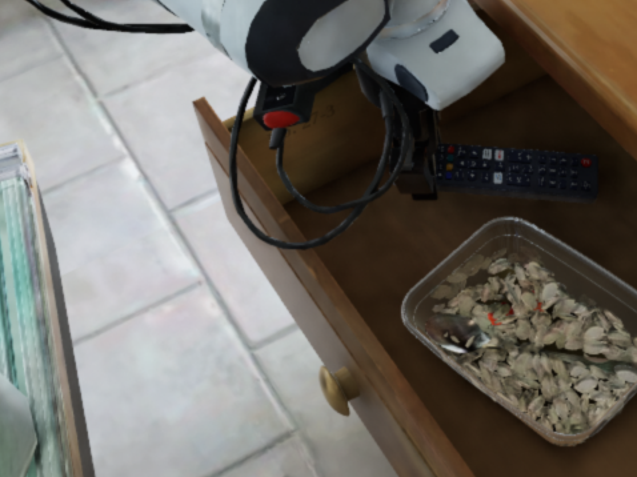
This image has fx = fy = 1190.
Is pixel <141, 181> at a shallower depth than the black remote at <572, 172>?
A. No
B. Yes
A. No
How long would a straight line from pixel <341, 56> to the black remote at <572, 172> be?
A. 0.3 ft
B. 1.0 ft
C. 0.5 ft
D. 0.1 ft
B. 1.0 ft
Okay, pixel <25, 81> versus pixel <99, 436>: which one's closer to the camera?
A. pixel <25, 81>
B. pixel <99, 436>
B. pixel <99, 436>
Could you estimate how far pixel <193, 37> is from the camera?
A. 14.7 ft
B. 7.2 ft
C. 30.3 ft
B. 7.2 ft
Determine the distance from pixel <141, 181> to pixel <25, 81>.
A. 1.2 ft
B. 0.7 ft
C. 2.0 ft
A. 1.2 ft
